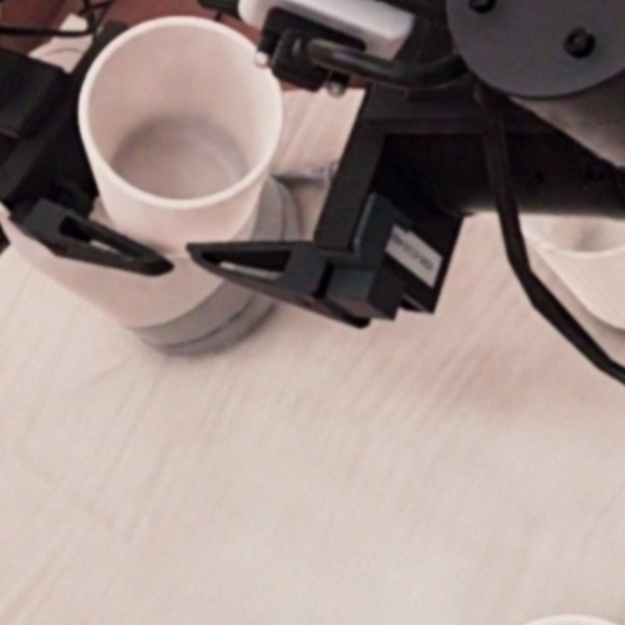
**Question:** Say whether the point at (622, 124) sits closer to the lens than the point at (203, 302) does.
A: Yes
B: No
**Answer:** A: Yes

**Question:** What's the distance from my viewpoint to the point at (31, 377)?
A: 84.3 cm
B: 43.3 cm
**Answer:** A: 84.3 cm

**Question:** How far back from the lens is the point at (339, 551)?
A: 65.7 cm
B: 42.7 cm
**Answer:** A: 65.7 cm

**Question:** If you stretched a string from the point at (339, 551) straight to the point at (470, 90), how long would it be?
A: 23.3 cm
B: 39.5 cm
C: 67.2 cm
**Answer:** B: 39.5 cm

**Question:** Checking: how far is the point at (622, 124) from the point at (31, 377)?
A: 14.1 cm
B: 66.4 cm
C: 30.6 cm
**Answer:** B: 66.4 cm

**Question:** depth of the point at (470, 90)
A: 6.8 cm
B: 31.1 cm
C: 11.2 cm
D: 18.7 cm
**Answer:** B: 31.1 cm

